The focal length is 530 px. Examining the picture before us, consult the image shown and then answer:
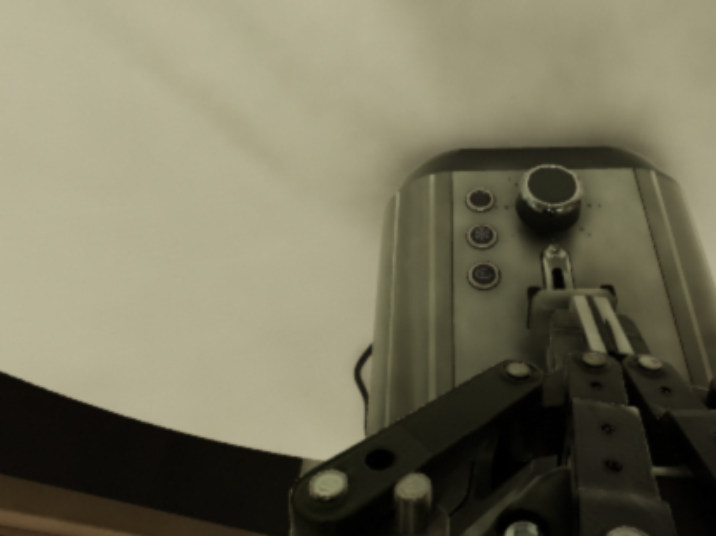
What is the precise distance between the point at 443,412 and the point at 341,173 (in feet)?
0.608

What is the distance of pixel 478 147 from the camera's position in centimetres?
24.4

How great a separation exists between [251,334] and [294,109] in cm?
20.0

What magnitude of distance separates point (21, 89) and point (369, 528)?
9.73 inches

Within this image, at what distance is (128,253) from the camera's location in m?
0.339

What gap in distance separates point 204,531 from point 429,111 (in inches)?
32.73

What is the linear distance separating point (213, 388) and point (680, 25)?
16.52 inches

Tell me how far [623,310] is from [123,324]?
1.097 ft

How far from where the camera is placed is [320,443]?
0.557 m

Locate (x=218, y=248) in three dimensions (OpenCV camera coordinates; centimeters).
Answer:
(-7.3, -1.2, 32.7)

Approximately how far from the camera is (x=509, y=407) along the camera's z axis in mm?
102

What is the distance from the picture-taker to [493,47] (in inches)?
8.03

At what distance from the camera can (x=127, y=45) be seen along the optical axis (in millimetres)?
231

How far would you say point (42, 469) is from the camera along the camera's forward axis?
30.40 inches

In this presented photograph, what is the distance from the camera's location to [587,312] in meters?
0.140

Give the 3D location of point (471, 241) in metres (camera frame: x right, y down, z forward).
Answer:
(0.046, -0.011, 0.204)

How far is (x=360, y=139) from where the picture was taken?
25.1 centimetres

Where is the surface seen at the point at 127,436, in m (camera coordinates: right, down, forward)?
(-0.308, 0.236, 0.853)
